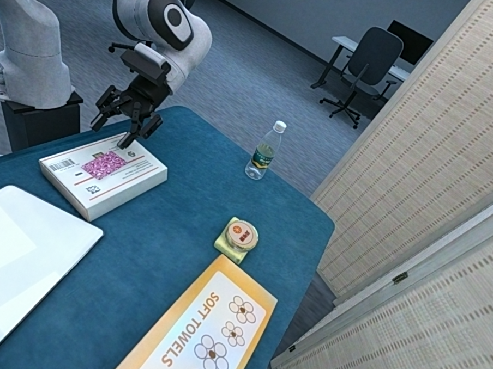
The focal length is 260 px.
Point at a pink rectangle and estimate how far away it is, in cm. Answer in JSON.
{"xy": [95, 166], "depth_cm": 59.5}
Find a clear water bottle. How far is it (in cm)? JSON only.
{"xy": [268, 146], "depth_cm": 75.6}
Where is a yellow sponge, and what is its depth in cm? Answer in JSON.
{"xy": [225, 250], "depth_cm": 59.8}
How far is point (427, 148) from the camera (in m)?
1.020
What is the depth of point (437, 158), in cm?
100.2
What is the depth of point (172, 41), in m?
0.549
